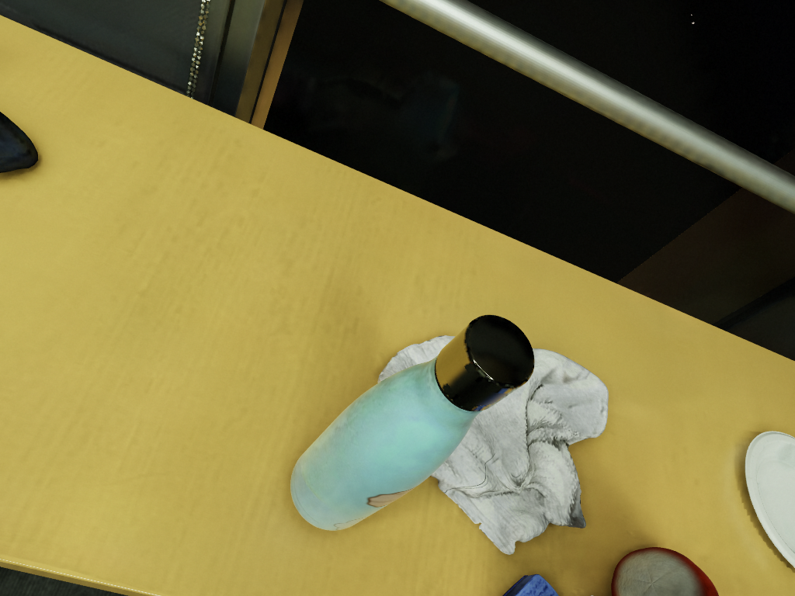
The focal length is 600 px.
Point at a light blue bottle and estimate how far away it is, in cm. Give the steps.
Location: (364, 446)
Opposite edges: (347, 407), (412, 489)
Size in the image = √((412 - 347)² + (489 - 407)²) = 105 px
Real size ≈ 6.3 cm
Depth = focal length · real size / size in the image = 600 · 6.3 / 105 = 36.0 cm
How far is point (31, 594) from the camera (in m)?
0.96
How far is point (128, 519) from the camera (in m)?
0.41
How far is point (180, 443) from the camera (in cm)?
45.4
